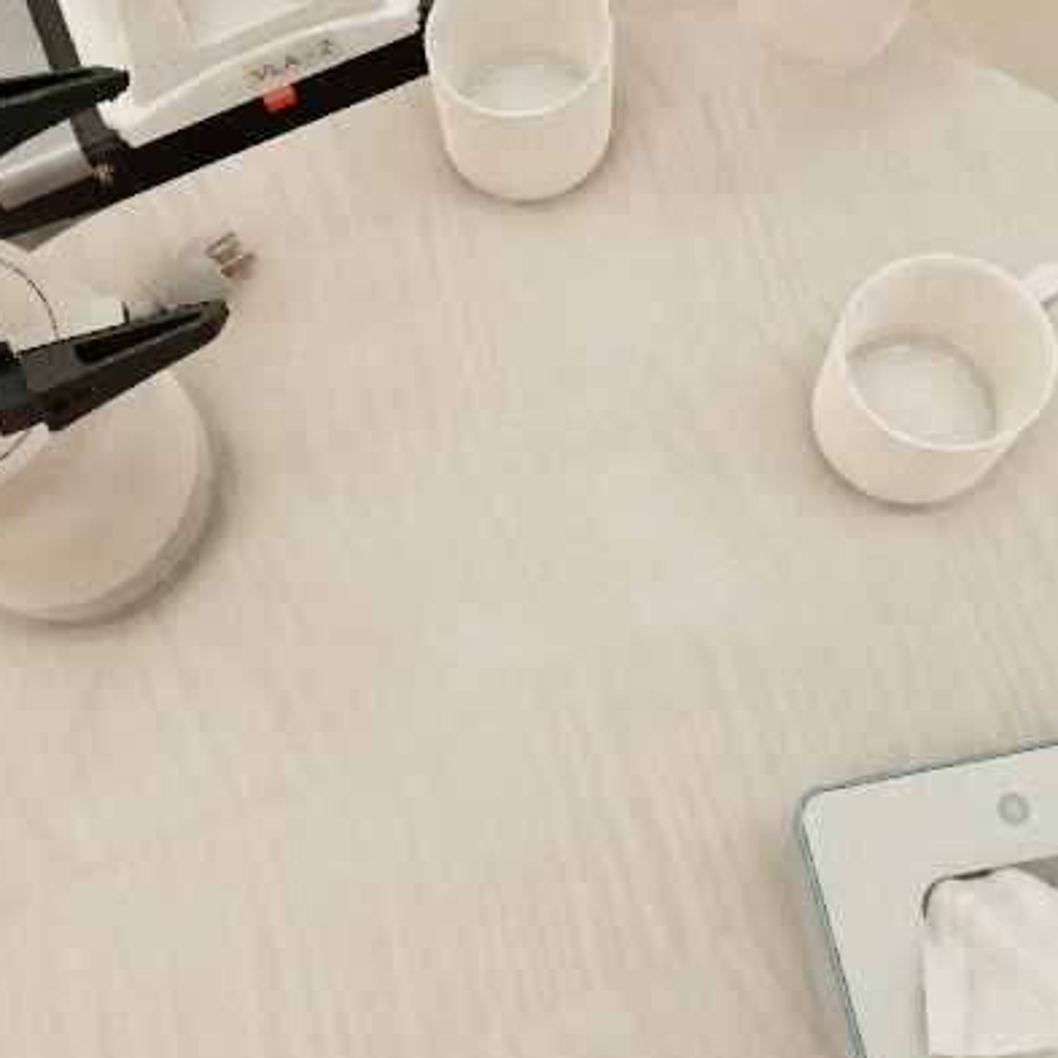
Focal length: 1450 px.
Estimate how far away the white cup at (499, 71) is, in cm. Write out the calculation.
Real size ≈ 8.8 cm
Opposite edges: (430, 71), (613, 71)
Size in the image = 613 - 430 = 183 px
Distance from the camera = focal length * real size / size in the image = 1450 * 8.8 / 183 = 69.7 cm
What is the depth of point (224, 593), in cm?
72.2
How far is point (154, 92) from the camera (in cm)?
83.3
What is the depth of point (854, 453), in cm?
66.2
